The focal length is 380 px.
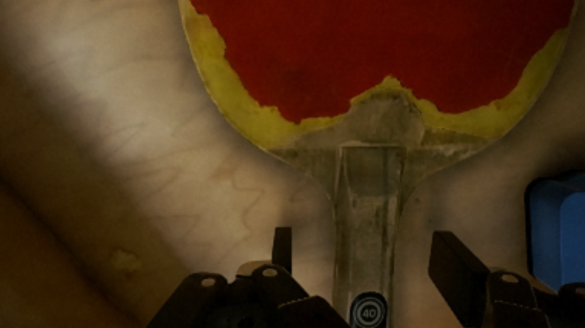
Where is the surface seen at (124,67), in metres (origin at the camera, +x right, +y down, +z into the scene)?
(-0.069, -0.040, 0.156)

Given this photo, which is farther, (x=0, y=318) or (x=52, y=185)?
(x=52, y=185)

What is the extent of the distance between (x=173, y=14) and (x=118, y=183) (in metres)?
0.076

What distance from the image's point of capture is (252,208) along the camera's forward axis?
17.1 cm

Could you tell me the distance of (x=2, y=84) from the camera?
154 millimetres

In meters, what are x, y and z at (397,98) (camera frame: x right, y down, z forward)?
(0.042, -0.026, 0.154)

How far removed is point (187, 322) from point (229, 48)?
0.098 metres

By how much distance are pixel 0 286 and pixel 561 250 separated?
0.717ft

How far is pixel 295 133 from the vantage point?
5.97 inches

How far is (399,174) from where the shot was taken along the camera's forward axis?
15.3cm

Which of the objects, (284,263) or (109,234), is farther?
(109,234)

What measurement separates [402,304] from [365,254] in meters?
0.052

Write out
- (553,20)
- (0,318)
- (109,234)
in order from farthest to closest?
(109,234), (553,20), (0,318)

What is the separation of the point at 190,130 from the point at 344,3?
0.261ft

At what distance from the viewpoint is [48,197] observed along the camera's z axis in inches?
6.50

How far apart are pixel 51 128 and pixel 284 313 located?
0.132 m

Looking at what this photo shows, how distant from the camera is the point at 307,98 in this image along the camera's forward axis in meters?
0.148

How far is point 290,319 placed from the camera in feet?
0.292

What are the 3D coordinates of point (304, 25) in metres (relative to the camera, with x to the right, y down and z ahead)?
(0.004, -0.051, 0.144)

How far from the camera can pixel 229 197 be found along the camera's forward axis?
17.0 centimetres

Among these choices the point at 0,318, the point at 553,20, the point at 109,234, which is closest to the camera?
the point at 0,318

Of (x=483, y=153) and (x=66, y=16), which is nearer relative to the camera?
(x=66, y=16)

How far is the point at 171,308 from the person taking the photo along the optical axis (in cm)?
9.6
